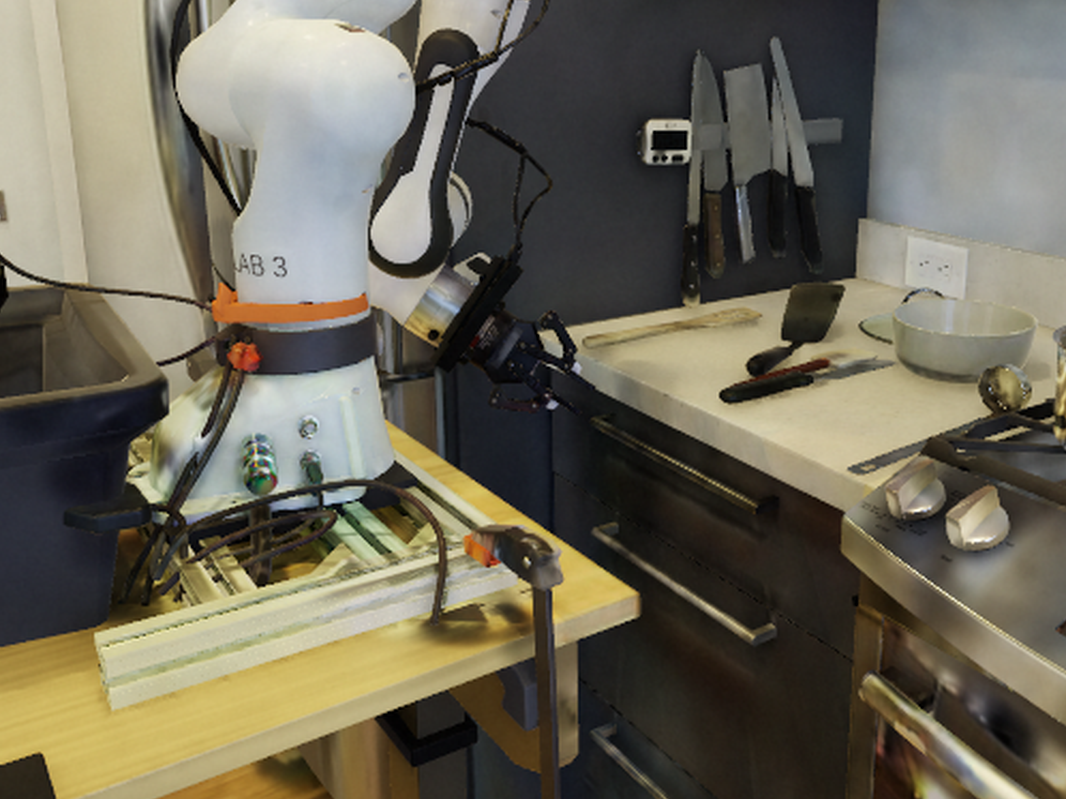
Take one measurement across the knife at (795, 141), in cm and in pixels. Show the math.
Physical size ~ 36.4 cm
Edge pixels: (782, 51), (816, 274)
Size in the image = sqrt((816 - 782)**2 + (274 - 51)**2) = 226 px
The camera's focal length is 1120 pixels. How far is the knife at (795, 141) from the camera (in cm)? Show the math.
Distance = focal length * physical size / size in the image = 1120 * 36.4 / 226 = 180.4 cm
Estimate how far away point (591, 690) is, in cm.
162.9
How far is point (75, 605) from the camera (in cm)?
81.2
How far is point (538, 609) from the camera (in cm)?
81.0
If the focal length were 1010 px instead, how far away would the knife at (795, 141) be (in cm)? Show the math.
Distance = focal length * physical size / size in the image = 1010 * 36.4 / 226 = 162.7 cm
